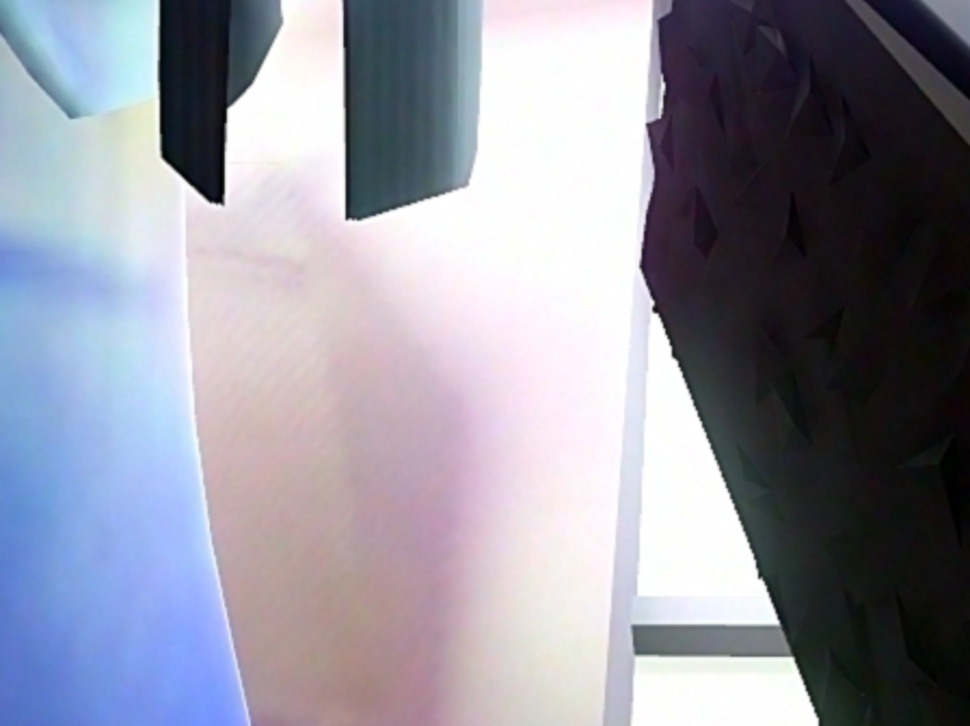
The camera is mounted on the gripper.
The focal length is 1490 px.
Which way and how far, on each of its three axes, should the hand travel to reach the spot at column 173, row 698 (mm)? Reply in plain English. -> 31 millimeters left, 226 millimeters down and 172 millimeters forward in the gripper frame.
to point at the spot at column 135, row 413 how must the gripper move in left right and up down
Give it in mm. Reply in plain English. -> Approximately 39 millimeters left and 167 millimeters down.
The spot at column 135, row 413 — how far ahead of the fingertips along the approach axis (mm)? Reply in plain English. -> Something like 201 millimeters.
